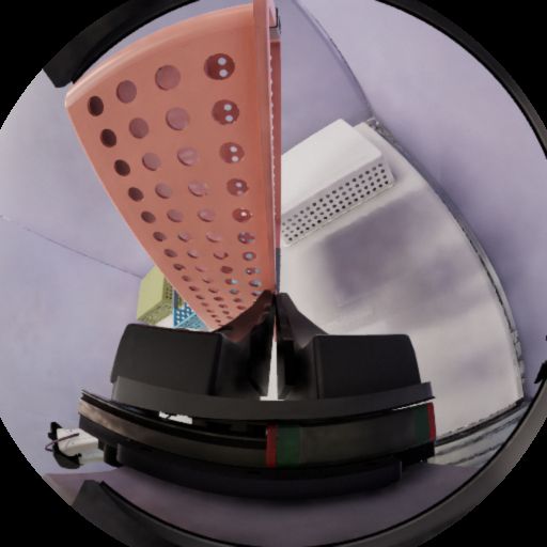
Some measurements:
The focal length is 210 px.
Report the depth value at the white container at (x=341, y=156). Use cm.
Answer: 36 cm
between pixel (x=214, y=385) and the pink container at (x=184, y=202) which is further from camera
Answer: the pink container at (x=184, y=202)
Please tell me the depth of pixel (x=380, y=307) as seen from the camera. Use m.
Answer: 0.31 m
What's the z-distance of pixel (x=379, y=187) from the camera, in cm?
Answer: 36 cm
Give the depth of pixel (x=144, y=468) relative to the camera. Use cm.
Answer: 2 cm
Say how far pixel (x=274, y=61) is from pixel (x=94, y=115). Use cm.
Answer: 20 cm
